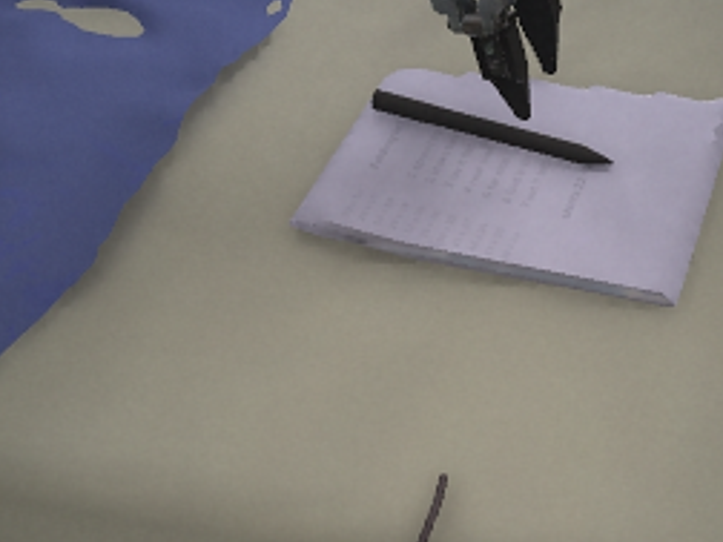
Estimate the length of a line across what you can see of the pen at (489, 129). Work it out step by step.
True span ≈ 14.0 cm
Edge pixels: (373, 98), (613, 162)
Apparent span = √((613 - 373)² + (162 - 98)²) = 248 px
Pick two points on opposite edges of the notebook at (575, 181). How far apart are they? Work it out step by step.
True span ≈ 20.1 cm
Edge pixels: (344, 139), (708, 205)
Apparent span = √((708 - 344)² + (205 - 139)²) = 370 px
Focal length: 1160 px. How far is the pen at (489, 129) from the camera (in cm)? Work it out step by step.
Distance from the camera = focal length × true span / apparent span = 1160 × 14.0 / 248 = 65.5 cm
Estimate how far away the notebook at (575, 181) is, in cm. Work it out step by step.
Distance from the camera = focal length × true span / apparent span = 1160 × 20.1 / 370 = 63.0 cm
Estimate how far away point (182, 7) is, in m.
0.72
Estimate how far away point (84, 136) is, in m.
0.65
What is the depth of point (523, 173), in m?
0.62
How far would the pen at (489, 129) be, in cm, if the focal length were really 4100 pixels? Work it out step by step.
Distance from the camera = focal length × true span / apparent span = 4100 × 14.0 / 248 = 231.5 cm
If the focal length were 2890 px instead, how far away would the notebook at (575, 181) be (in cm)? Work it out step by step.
Distance from the camera = focal length × true span / apparent span = 2890 × 20.1 / 370 = 157.0 cm
